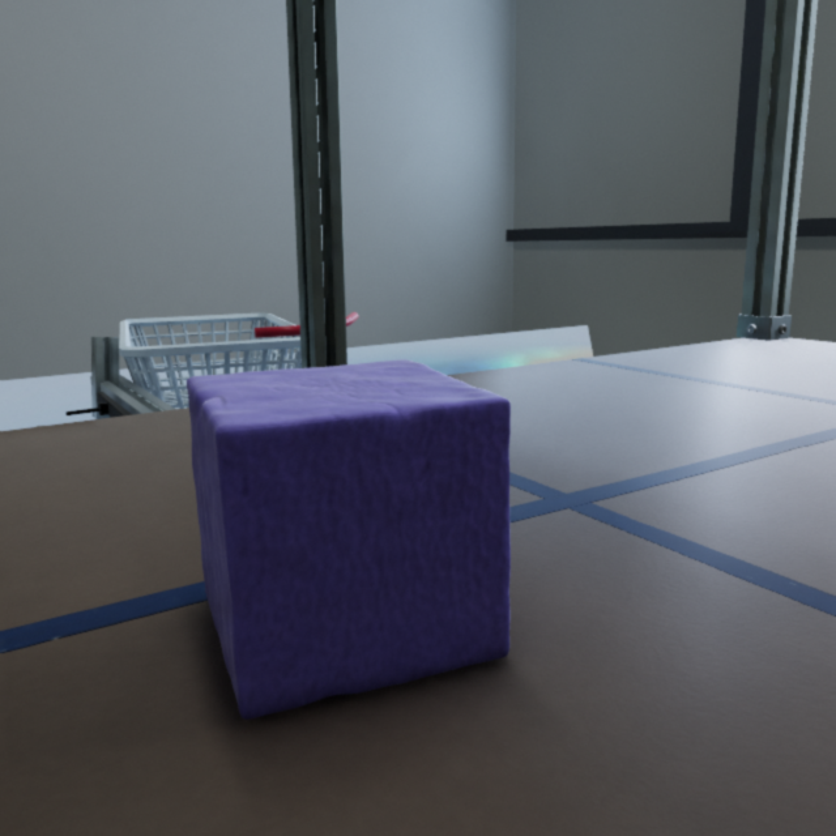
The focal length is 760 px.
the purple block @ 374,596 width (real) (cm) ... 6.9
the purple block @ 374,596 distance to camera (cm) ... 15.5
